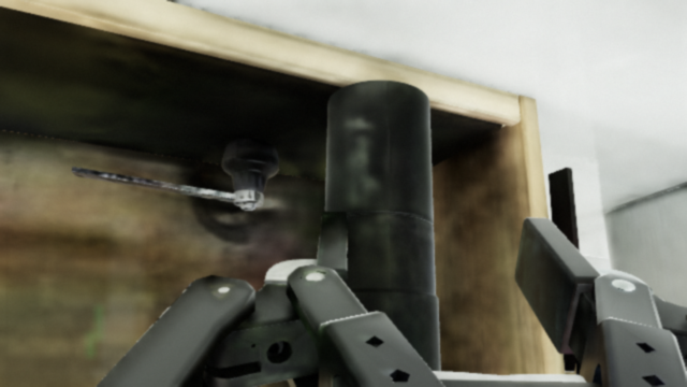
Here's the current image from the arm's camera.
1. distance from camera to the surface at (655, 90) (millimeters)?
Around 216 mm.
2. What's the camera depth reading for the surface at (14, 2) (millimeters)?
Around 147 mm.
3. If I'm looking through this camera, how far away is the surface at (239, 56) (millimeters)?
Around 171 mm.
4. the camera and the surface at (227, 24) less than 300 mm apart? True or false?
True.
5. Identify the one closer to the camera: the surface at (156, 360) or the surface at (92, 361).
The surface at (156, 360).
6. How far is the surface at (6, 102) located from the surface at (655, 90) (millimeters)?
Around 251 mm.
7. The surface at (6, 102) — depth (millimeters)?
Around 207 mm.
